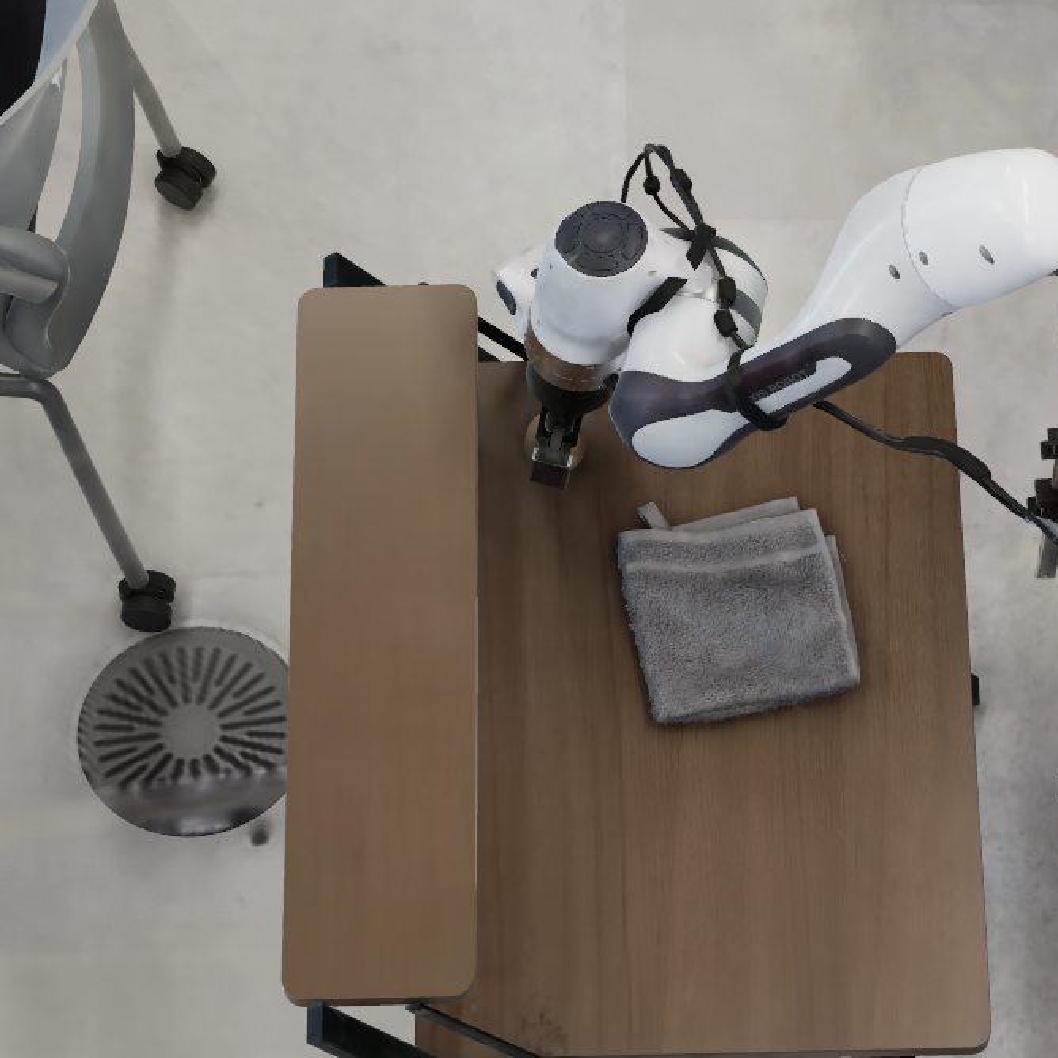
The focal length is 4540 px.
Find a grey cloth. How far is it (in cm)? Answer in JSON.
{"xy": [716, 658], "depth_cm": 368.9}
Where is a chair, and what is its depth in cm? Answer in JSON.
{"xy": [7, 143], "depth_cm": 393.7}
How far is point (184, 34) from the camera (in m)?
4.886
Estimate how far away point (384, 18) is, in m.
4.889
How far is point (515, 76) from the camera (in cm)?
484.6
